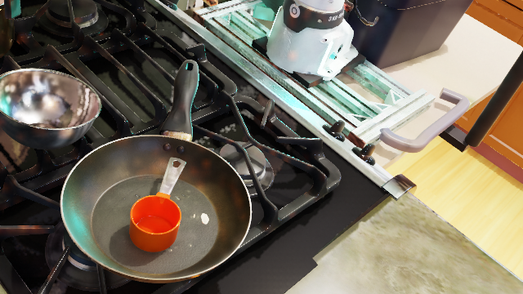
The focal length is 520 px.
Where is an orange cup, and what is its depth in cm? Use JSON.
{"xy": [153, 218], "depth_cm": 58.7}
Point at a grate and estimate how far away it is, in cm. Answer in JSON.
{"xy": [323, 169], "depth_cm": 77.5}
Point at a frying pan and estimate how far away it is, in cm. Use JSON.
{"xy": [200, 249], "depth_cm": 57.3}
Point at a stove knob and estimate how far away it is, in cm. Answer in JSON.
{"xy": [332, 130], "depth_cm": 88.7}
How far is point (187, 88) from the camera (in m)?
0.69
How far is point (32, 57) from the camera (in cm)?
79.7
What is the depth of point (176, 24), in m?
1.01
